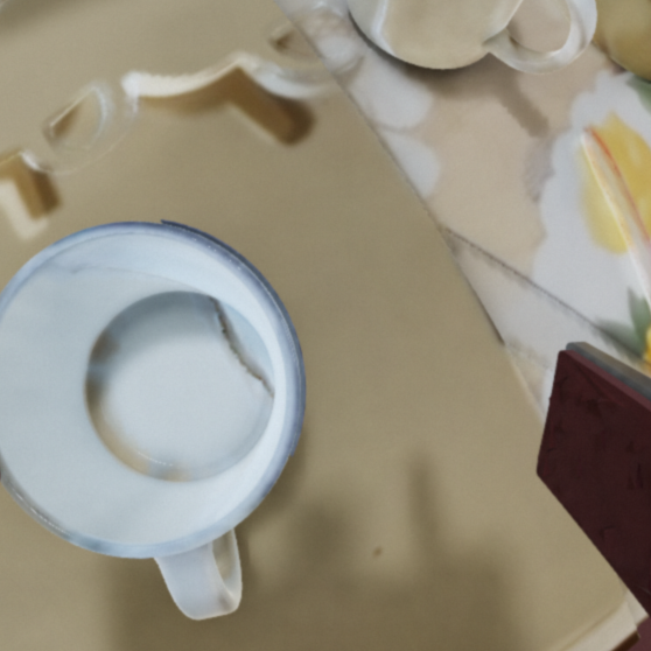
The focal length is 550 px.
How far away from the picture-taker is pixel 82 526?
0.119 meters

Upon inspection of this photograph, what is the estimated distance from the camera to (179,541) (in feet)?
0.382

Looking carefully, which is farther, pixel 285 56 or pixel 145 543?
pixel 285 56

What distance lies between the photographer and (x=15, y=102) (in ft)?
0.700

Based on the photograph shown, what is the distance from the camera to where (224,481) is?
6.88 inches

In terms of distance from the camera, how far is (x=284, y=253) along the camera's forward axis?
0.221m

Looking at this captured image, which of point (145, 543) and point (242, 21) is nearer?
point (145, 543)

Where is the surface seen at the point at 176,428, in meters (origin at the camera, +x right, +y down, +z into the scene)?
(-0.057, 0.041, 0.204)

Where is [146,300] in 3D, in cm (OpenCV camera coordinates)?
(-6.9, -0.9, 20.3)

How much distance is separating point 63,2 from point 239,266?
0.211 meters

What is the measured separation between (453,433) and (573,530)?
0.079m

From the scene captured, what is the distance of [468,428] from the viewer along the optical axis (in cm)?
22.3

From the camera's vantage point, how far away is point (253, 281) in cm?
12.4

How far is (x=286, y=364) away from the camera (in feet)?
0.405

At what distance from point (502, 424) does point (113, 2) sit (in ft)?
0.885

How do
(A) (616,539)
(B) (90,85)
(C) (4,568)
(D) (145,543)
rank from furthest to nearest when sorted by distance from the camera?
(B) (90,85)
(C) (4,568)
(D) (145,543)
(A) (616,539)

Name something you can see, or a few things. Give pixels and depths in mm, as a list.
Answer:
- mug (151, 422): 203 mm
